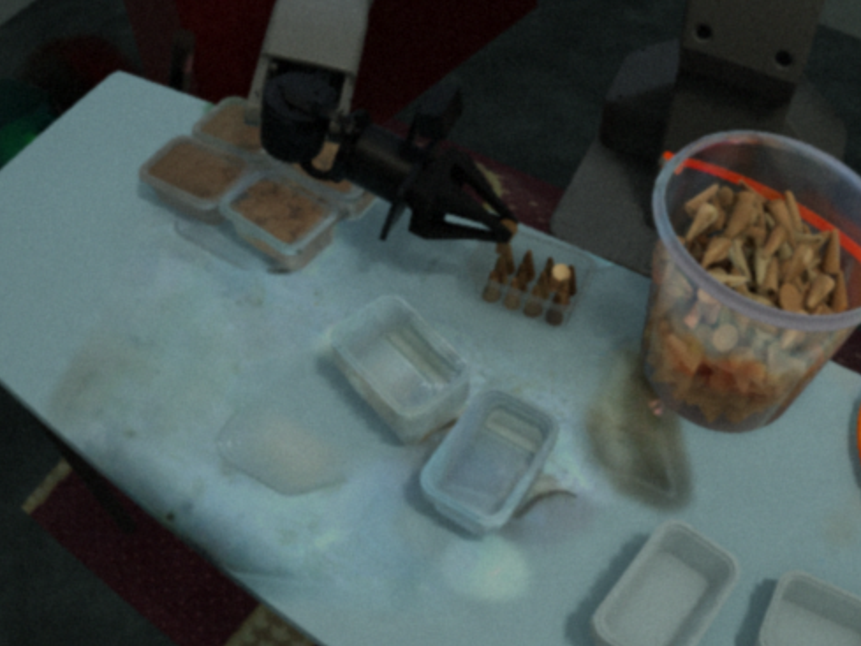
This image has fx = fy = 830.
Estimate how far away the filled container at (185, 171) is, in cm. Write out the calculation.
True size: about 7.8 cm
Opposite edges: (176, 207), (208, 144)
Apparent size = sqrt((208 - 176)^2 + (207 - 144)^2) = 71 px
Depth = focal length * true size / apparent size = 830 * 7.8 / 71 = 91.2 cm
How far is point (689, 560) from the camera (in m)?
0.576
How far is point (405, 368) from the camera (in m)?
0.707
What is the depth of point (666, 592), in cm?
57.0
